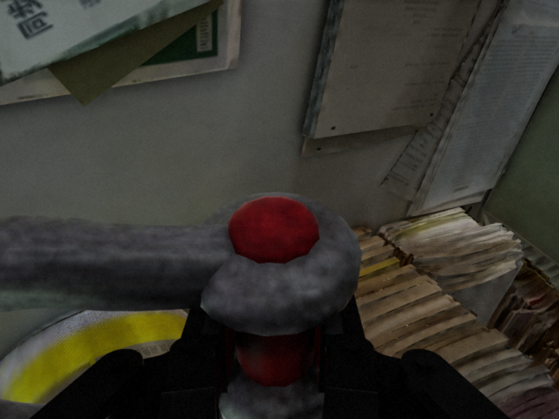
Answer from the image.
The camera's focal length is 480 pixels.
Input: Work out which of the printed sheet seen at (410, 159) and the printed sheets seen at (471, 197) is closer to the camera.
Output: the printed sheet
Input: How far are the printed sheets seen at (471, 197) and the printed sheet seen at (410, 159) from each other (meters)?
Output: 0.241 m
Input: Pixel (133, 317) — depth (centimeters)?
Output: 50.6 cm
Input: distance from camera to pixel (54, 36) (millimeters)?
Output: 293 mm
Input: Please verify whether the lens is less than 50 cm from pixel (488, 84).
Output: nope
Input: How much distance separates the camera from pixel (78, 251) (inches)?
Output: 4.6 in
